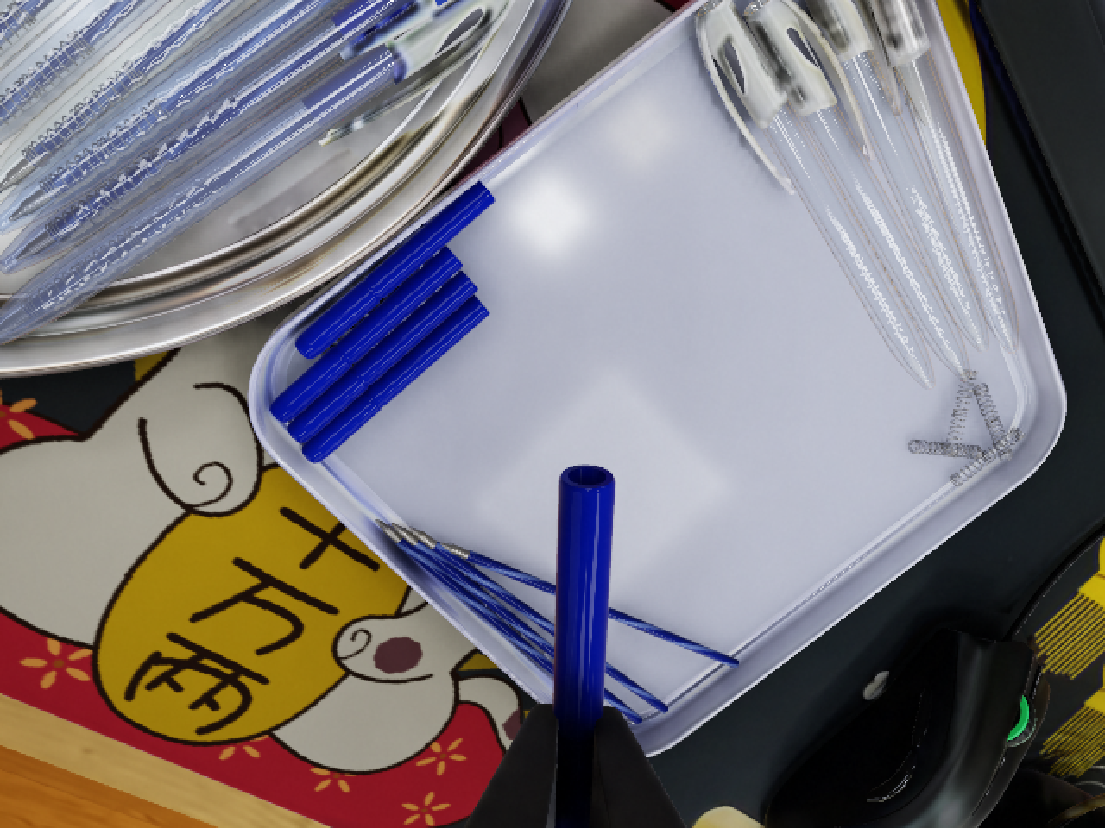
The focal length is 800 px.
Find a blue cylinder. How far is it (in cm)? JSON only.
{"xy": [351, 382], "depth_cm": 18.6}
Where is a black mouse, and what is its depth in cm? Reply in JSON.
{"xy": [931, 740], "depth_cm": 27.7}
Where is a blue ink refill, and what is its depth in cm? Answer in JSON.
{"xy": [442, 563], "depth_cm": 21.7}
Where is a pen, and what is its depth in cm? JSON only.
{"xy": [301, 116], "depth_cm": 15.8}
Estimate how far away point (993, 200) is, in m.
0.213
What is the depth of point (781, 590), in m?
0.263
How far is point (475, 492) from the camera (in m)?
0.215
